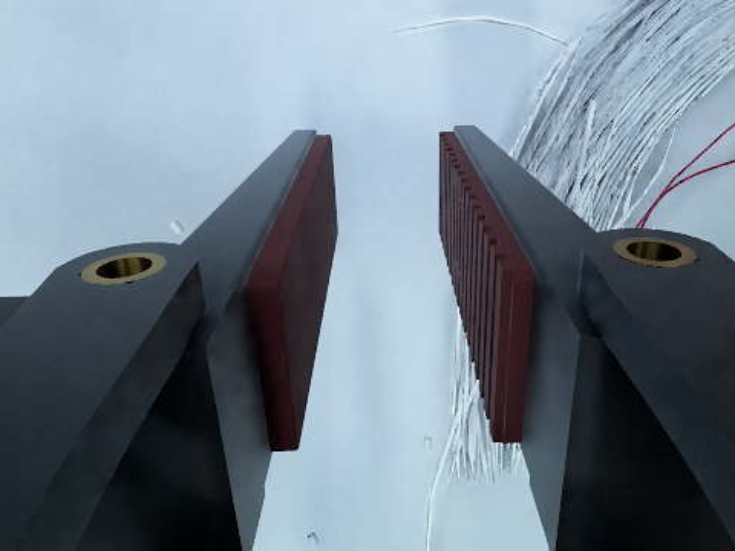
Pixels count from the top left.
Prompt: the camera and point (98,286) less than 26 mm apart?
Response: nope

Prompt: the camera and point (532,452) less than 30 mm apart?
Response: nope

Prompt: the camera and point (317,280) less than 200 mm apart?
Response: yep

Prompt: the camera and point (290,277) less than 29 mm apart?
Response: nope

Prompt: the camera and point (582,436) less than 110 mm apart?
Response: yep

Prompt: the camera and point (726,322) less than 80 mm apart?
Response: yep

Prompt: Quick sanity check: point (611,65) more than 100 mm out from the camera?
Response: yep

